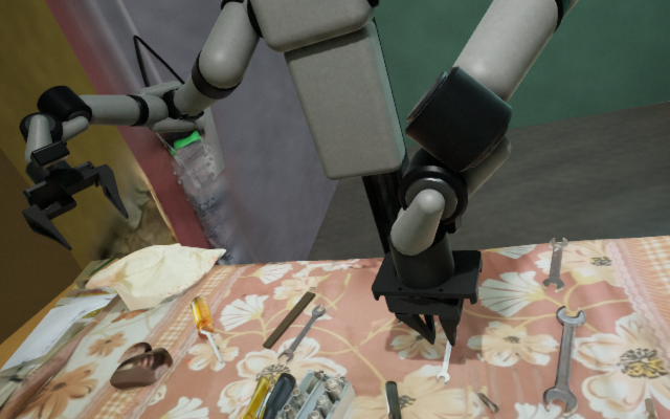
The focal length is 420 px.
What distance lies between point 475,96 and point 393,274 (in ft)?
0.67

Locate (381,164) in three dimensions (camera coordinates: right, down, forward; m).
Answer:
(0.093, -0.089, 0.831)

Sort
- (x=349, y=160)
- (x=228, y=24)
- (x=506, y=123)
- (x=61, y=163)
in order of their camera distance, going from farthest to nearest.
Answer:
1. (x=349, y=160)
2. (x=228, y=24)
3. (x=61, y=163)
4. (x=506, y=123)

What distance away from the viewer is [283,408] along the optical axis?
1.485 ft

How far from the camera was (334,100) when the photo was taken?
787 millimetres

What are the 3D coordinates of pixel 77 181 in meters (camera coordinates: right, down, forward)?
(-0.398, -0.043, 0.643)

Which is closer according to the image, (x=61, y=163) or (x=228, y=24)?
(x=61, y=163)

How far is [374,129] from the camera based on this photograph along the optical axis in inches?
31.30

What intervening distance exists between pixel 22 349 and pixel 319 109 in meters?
1.07

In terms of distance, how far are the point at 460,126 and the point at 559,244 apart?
366 mm

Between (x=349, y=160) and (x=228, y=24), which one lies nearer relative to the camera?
(x=228, y=24)

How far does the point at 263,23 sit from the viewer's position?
0.72 m

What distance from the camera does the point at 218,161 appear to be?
1.54 m

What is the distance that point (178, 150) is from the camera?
1296 mm

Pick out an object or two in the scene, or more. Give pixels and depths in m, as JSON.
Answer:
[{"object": "flat dark brown bar", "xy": [295, 311], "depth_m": 0.613}, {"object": "large gray wrench", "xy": [562, 371], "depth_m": 0.411}]

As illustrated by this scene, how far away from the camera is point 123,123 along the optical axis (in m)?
0.83

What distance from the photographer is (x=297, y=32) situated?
711 millimetres

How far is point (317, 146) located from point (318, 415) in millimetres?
548
